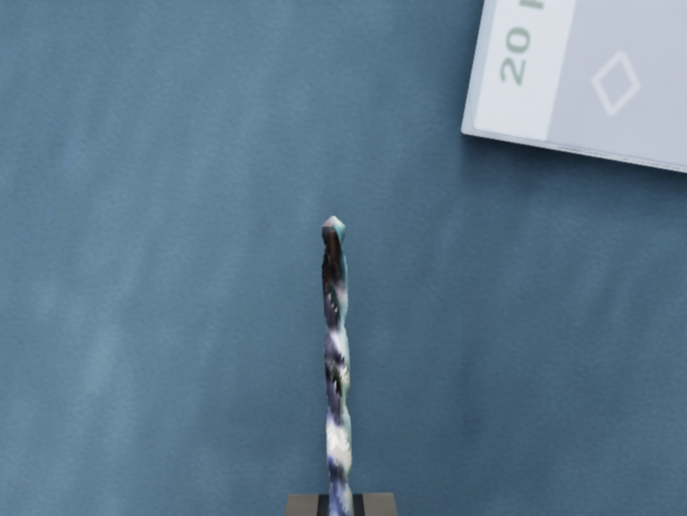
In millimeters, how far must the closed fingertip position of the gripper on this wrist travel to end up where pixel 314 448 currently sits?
69

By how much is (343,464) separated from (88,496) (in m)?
0.093

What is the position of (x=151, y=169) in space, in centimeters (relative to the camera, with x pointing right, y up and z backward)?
(-4.4, 2.0, -20.8)

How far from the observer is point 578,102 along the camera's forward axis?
18.5 cm

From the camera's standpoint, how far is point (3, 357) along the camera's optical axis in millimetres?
212

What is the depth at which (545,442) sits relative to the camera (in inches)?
8.45

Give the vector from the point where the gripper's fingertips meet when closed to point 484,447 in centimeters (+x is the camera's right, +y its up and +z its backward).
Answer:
(3.3, 0.5, -6.8)

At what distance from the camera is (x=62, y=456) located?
21.5cm

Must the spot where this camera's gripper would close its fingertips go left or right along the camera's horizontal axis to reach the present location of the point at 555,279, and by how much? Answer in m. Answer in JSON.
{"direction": "right", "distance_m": 0.049}

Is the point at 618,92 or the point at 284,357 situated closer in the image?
the point at 618,92

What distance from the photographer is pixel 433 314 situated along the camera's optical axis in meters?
0.212

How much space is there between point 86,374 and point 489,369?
94 mm

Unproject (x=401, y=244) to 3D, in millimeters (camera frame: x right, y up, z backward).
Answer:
(13, 3, -210)

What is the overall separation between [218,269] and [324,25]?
0.198 feet

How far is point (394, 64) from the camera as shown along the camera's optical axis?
0.206m

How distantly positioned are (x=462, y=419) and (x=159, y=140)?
9.6 cm

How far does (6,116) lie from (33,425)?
7.2cm

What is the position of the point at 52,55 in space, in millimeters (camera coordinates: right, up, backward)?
(-66, 46, -206)

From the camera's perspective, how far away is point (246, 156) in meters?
0.208

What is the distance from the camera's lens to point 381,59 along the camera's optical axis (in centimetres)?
20.6

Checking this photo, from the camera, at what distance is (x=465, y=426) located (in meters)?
0.214

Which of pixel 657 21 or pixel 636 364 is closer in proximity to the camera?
pixel 657 21

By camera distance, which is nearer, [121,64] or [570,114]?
[570,114]

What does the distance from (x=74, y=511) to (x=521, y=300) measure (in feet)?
0.384
